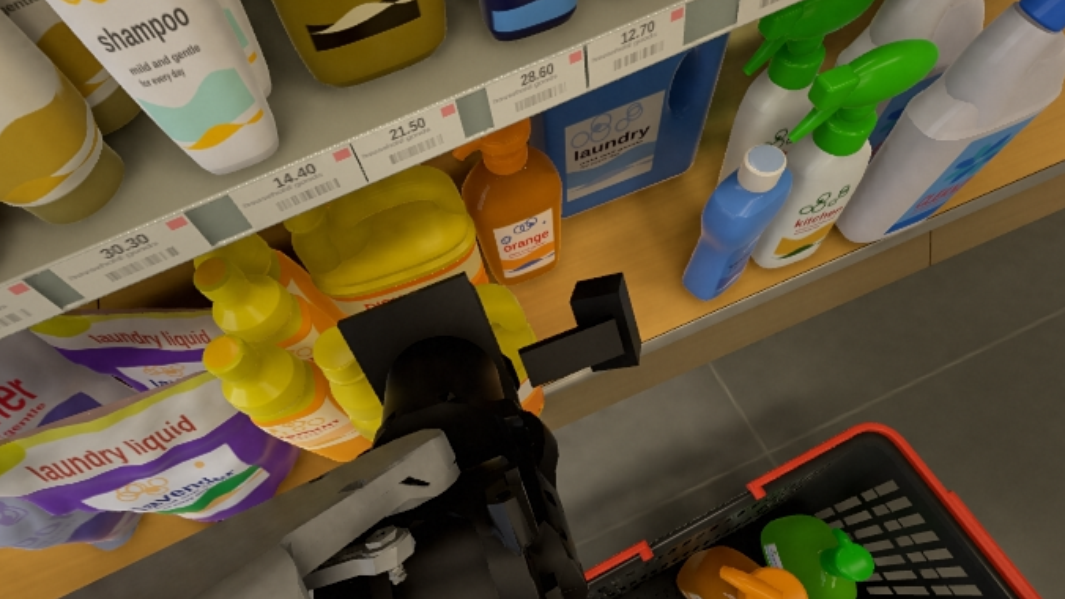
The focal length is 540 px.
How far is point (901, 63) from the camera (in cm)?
35.8
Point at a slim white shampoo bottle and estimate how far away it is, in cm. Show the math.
Location: (200, 93)
Edge pixels: (120, 84), (217, 0)
Size in the image = sqrt((217 - 120)^2 + (84 - 0)^2) = 128 px
Real size ≈ 4.9 cm
Distance from the camera = focal length * real size / size in the image = 540 * 4.9 / 128 = 20.7 cm
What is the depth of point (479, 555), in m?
0.141
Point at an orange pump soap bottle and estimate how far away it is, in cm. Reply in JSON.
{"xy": [495, 202], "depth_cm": 45.3}
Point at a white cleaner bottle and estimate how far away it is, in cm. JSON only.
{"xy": [982, 114], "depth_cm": 39.1}
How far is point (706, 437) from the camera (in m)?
0.662
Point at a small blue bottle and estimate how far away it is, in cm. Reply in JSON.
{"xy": [750, 213], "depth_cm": 41.6}
